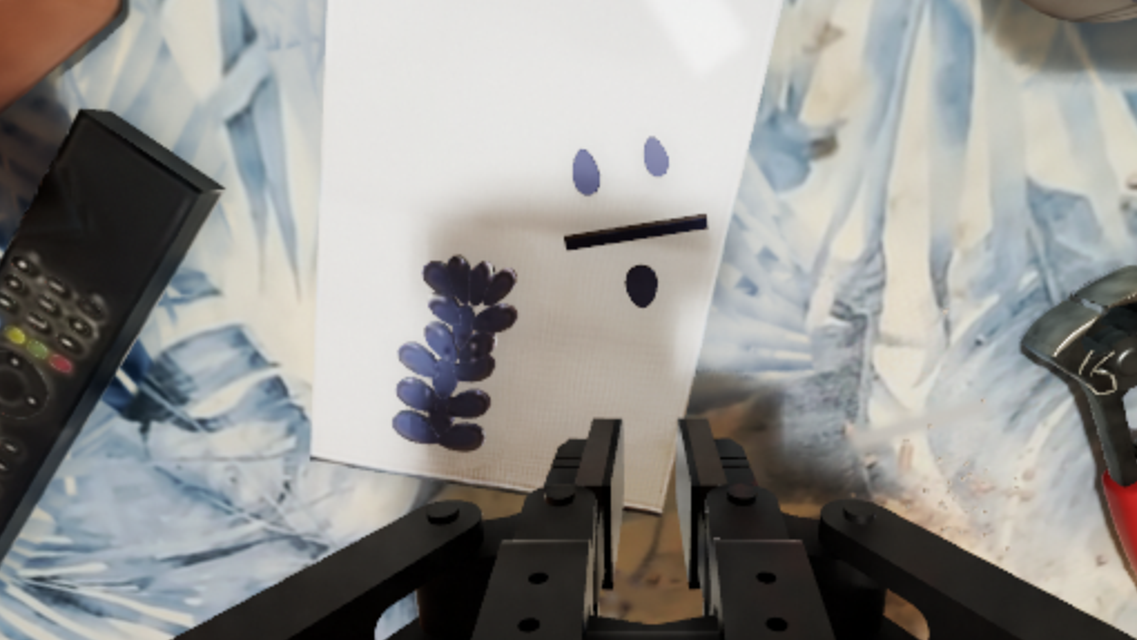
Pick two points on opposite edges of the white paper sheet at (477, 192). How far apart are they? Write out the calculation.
Actual size ≈ 14.7 cm
Edge pixels: (321, 156), (724, 250)
Size in pixels = √((724 − 321)² + (250 − 156)²) = 414 px
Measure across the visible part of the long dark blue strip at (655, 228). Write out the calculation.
Actual size ≈ 5.2 cm
Edge pixels: (564, 243), (706, 220)
Size in pixels = √((706 − 564)² + (243 − 220)²) = 144 px
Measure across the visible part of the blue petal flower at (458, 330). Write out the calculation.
Actual size ≈ 7.4 cm
Edge pixels: (429, 443), (475, 265)
Size in pixels = √((475 − 429)² + (443 − 265)²) = 184 px
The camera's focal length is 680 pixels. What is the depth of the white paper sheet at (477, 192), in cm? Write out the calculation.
Depth = focal length × actual size / size in pixels = 680 × 14.7 / 414 = 24.1 cm
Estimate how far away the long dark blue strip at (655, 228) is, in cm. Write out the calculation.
Depth = focal length × actual size / size in pixels = 680 × 5.2 / 144 = 24.6 cm
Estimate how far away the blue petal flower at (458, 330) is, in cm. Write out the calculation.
Depth = focal length × actual size / size in pixels = 680 × 7.4 / 184 = 27.3 cm
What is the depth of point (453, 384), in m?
0.263
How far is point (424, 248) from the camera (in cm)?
25.0
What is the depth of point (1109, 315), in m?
0.259
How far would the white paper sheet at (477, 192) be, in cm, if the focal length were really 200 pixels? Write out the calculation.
Depth = focal length × actual size / size in pixels = 200 × 14.7 / 414 = 7.1 cm
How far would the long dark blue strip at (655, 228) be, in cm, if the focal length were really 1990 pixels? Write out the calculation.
Depth = focal length × actual size / size in pixels = 1990 × 5.2 / 144 = 71.9 cm
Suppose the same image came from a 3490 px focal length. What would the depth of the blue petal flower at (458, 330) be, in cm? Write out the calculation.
Depth = focal length × actual size / size in pixels = 3490 × 7.4 / 184 = 140.4 cm
